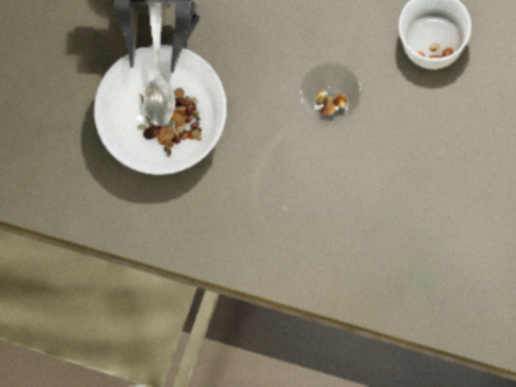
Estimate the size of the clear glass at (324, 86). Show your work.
Actual size ≈ 7.6 cm
Edge pixels: (309, 71), (352, 114)
Size in pixels = sqrt((352 - 309)^2 + (114 - 71)^2) = 61 px
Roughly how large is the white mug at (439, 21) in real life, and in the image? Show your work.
Actual size ≈ 9.3 cm
Edge pixels: (409, 56), (458, 0)
Size in pixels = sqrt((458 - 409)^2 + (56 - 0)^2) = 74 px
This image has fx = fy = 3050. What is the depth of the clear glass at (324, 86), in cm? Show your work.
Distance = focal length * actual size / size in pixels = 3050 * 7.6 / 61 = 380.0 cm
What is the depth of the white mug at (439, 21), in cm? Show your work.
Distance = focal length * actual size / size in pixels = 3050 * 9.3 / 74 = 383.3 cm
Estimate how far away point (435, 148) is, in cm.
381.6
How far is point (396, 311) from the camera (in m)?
3.77
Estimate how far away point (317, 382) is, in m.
4.66
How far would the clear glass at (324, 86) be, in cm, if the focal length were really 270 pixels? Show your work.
Distance = focal length * actual size / size in pixels = 270 * 7.6 / 61 = 33.6 cm
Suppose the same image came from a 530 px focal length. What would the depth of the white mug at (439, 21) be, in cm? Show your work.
Distance = focal length * actual size / size in pixels = 530 * 9.3 / 74 = 66.6 cm
